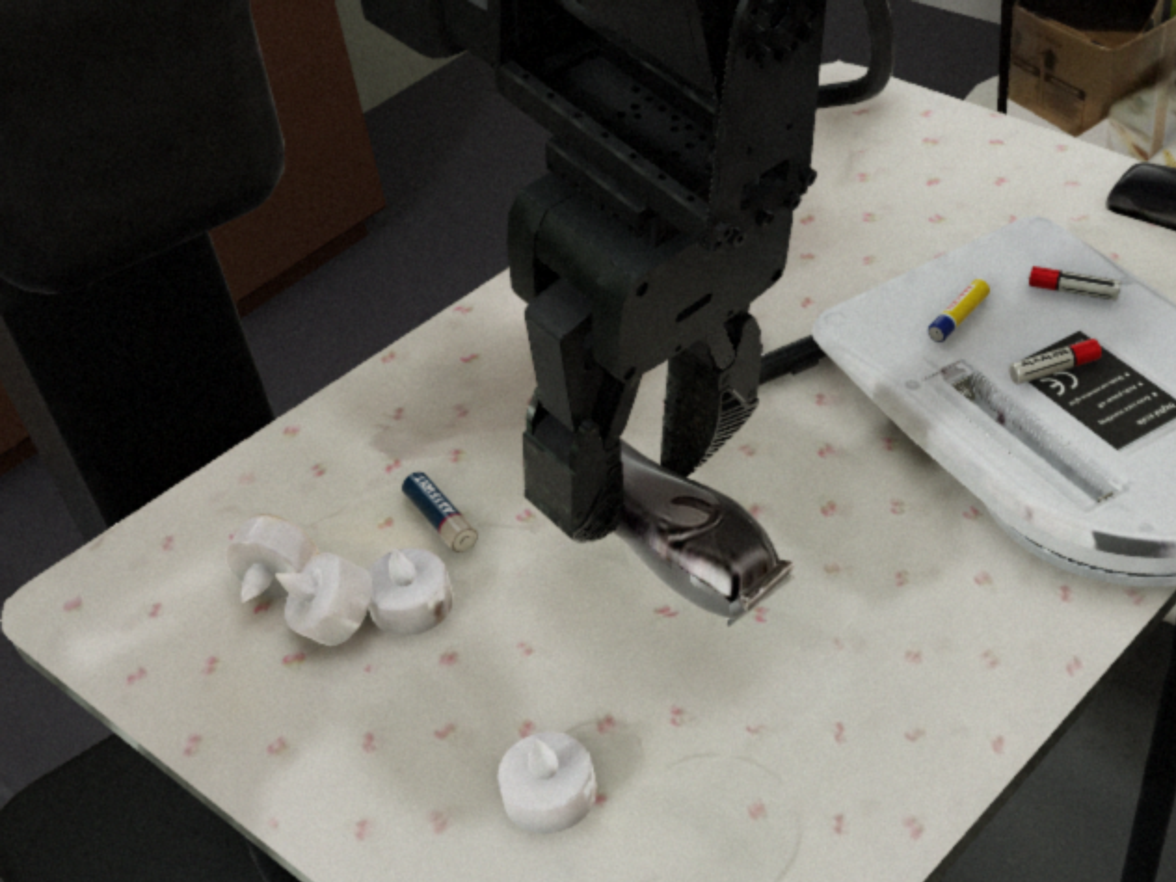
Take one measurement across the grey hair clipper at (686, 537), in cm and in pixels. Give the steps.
Real span: about 4.2 cm
Edges: (658, 580), (718, 491)
Span in the image = sqrt((718 - 658)^2 + (580 - 491)^2) = 107 px
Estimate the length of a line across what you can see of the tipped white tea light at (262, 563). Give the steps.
Real span: about 3.8 cm
Edges: (242, 593), (292, 521)
Span in the image = sqrt((292 - 242)^2 + (593 - 521)^2) = 88 px
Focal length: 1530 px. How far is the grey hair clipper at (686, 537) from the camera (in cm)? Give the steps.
Distance from the camera = focal length * real span / span in the image = 1530 * 4.2 / 107 = 60.1 cm
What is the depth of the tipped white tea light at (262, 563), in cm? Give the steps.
Distance from the camera = focal length * real span / span in the image = 1530 * 3.8 / 88 = 66.1 cm
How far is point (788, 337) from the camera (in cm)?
79.6
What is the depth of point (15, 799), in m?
1.611
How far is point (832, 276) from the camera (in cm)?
83.1
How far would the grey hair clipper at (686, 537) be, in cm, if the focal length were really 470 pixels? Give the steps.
Distance from the camera = focal length * real span / span in the image = 470 * 4.2 / 107 = 18.4 cm
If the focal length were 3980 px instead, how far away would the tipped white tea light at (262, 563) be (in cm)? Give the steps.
Distance from the camera = focal length * real span / span in the image = 3980 * 3.8 / 88 = 171.9 cm
